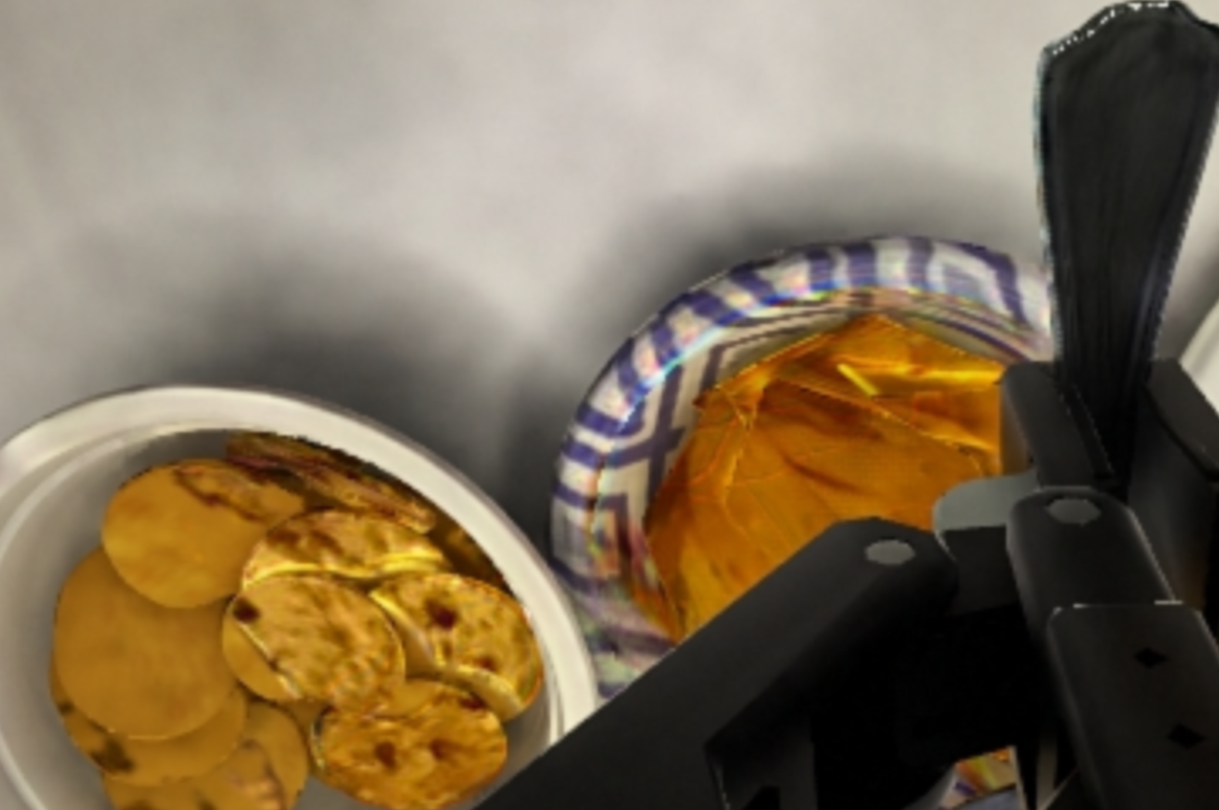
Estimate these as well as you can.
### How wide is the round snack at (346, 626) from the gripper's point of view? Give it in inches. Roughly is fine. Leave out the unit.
2

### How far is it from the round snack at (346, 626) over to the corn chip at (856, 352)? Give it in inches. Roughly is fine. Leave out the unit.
5

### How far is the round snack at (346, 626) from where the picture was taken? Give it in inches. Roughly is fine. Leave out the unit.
12

